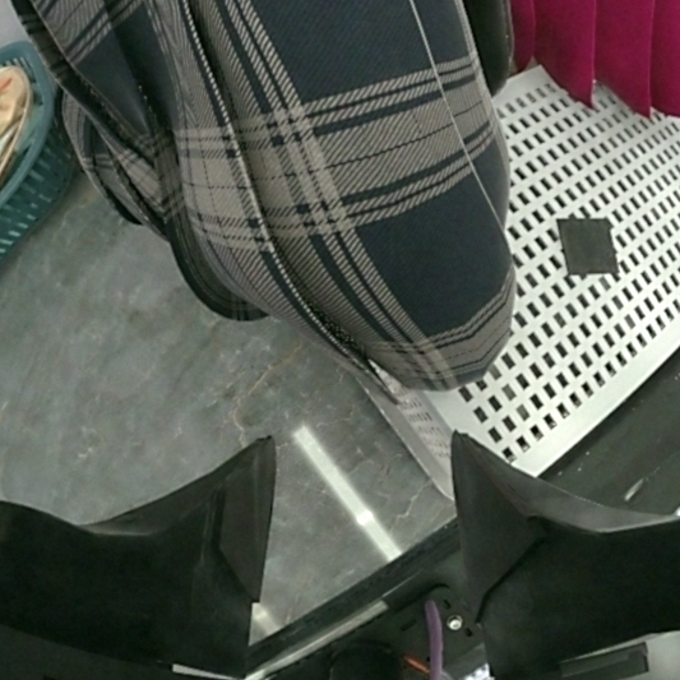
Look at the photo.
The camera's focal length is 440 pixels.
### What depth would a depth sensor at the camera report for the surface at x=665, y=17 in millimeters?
151 mm

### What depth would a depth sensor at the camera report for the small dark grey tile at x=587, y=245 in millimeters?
233 mm

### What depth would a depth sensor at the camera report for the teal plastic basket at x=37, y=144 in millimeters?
298 mm

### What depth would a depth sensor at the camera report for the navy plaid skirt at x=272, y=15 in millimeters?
79 mm

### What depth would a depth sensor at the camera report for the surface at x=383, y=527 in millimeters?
326 mm

